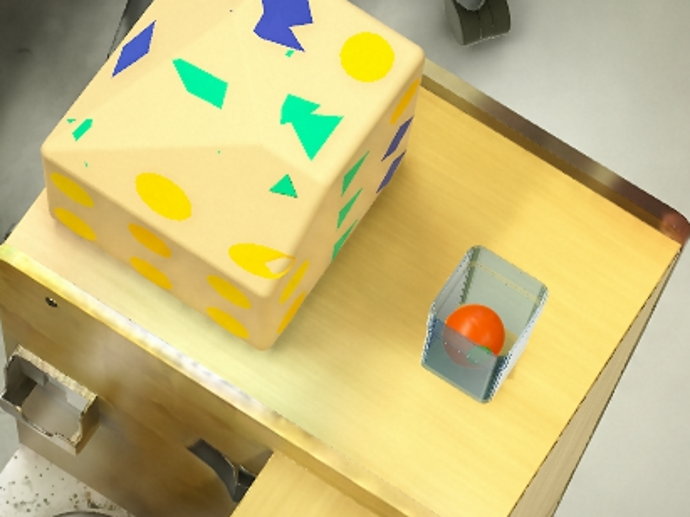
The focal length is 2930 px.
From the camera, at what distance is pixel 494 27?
3.102 meters

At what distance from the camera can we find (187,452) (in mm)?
2095

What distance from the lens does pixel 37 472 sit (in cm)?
237.3

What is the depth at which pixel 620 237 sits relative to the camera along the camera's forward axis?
6.552ft

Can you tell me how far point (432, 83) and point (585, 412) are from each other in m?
0.265

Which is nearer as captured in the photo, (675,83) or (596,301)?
(596,301)

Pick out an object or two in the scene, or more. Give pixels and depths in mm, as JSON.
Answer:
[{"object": "large colorful cube", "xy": [222, 98], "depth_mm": 1830}, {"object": "clear container", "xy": [454, 356], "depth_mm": 1899}]

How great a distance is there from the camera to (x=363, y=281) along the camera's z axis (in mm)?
1976

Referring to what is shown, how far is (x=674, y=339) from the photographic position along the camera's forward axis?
3.043 meters

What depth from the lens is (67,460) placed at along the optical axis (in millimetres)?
2337

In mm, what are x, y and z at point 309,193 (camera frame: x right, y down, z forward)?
(-22, -40, 1811)

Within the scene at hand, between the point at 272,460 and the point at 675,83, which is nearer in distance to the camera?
the point at 272,460

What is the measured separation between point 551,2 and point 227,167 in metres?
1.389

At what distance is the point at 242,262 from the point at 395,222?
18.2 cm

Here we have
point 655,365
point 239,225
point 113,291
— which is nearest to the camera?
point 239,225

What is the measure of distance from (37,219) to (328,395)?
231mm

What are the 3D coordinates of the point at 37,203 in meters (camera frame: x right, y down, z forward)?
(-0.208, -0.037, 1.981)

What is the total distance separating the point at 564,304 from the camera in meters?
1.978
